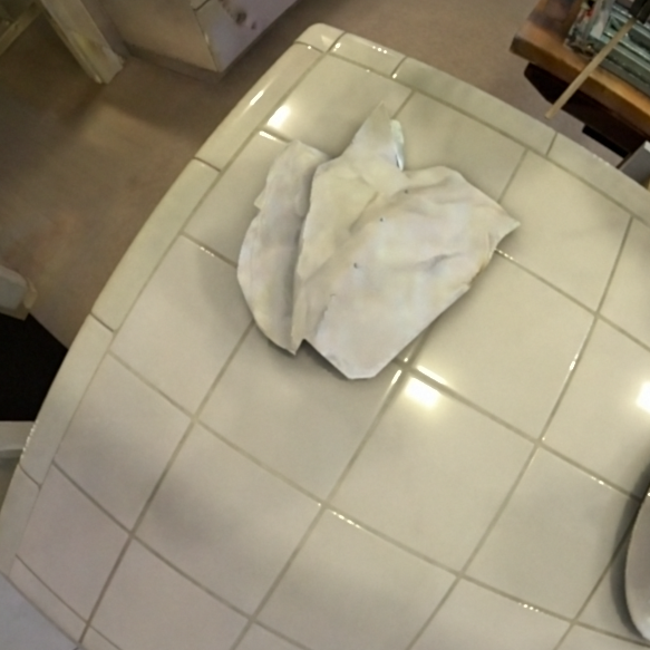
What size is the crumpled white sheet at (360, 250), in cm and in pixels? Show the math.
True size ≈ 15.5 cm
Edge pixels: (269, 170), (436, 317)
Size in the image = sqrt((436 - 269)^2 + (317 - 170)^2) = 222 px
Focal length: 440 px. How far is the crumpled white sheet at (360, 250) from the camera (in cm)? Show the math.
Depth = focal length * true size / size in the image = 440 * 15.5 / 222 = 30.7 cm
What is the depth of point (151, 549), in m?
0.273
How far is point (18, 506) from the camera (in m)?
0.270
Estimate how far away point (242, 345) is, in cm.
30.6
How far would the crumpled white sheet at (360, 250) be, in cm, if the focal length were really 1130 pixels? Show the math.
Depth = focal length * true size / size in the image = 1130 * 15.5 / 222 = 78.9 cm
